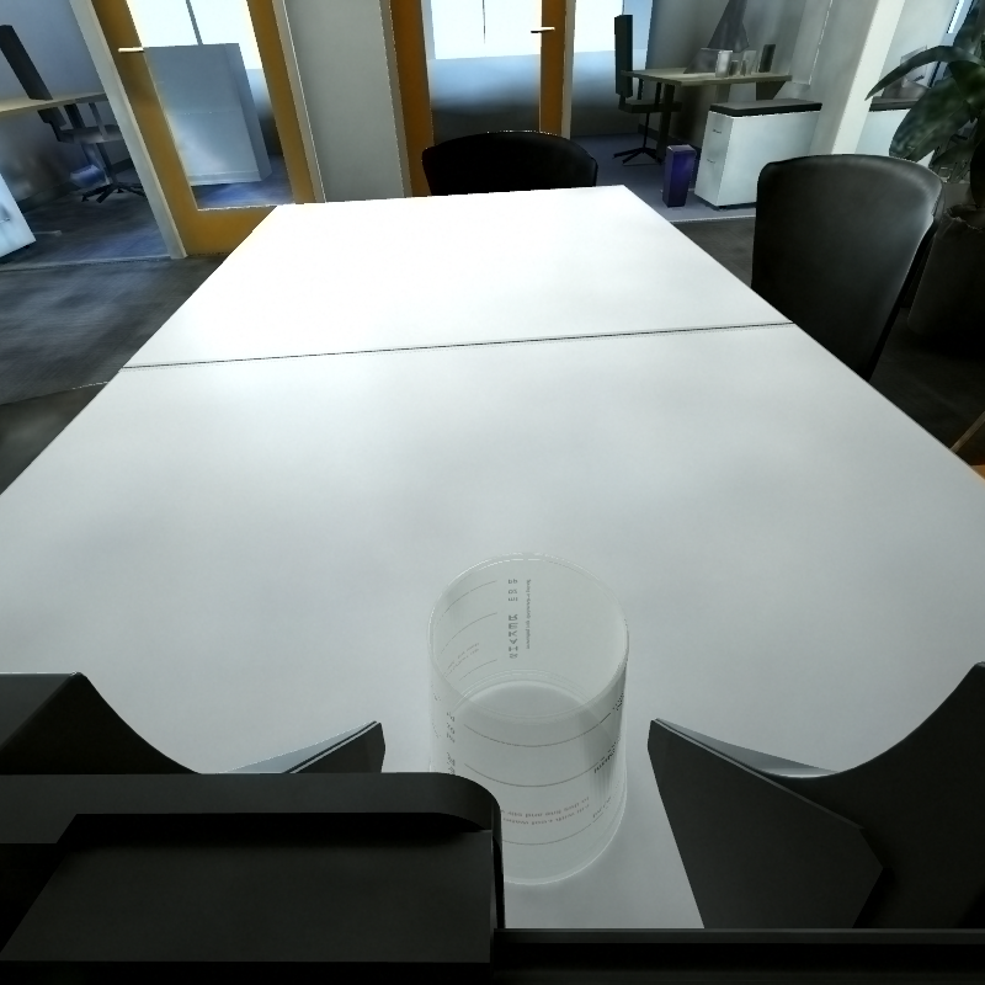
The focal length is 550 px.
Is the clear cup at x=502, y=680 left or right of the gripper, and by how much (mm)? Leave out the unit. Use signs: + is right.
Answer:
-3
The surface at x=333, y=502, relative to the gripper: left side or right side?
Answer:
left
Along the approach direction, how far must the gripper still advance to reach the clear cup at x=502, y=680 (mm)? Leave out the unit.
Answer:
19
